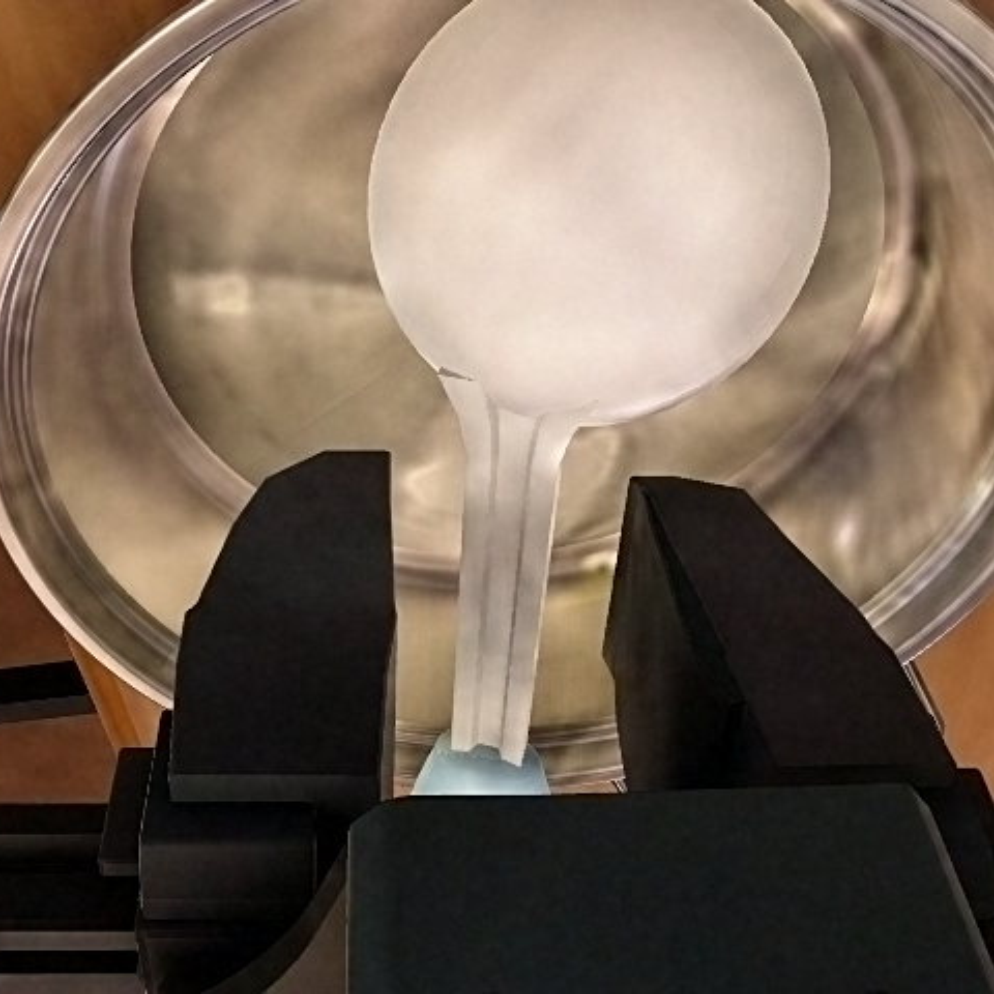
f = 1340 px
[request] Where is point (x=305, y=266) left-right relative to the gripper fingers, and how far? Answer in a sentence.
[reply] The sideways correction needed to align the end effector with point (x=305, y=266) is 20mm to the left.
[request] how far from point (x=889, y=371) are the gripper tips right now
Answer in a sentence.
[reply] The gap from the gripper tips to point (x=889, y=371) is around 50mm.
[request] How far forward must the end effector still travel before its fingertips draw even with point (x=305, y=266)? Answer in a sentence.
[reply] Ignoring sideways offset, point (x=305, y=266) is ahead of the fingertips along the gripper's pointing direction by 23mm.
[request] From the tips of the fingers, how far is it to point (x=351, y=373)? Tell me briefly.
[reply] Straight-line range from the fingertips to point (x=351, y=373): 29mm.
